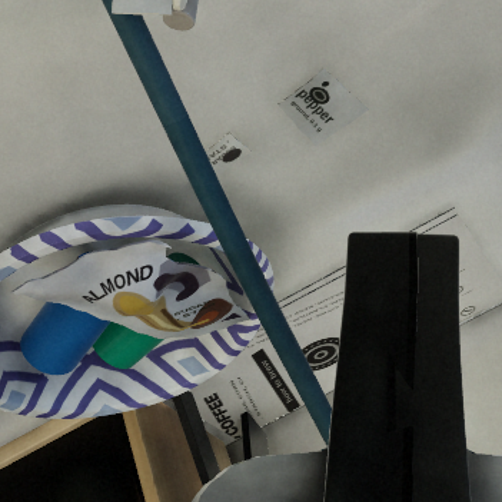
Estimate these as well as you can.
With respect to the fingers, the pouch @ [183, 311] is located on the left.
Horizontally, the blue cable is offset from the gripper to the left.
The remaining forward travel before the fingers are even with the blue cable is 16.3 centimeters.
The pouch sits 47.5 centimeters from the camera.
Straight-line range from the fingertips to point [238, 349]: 42.4 centimeters.
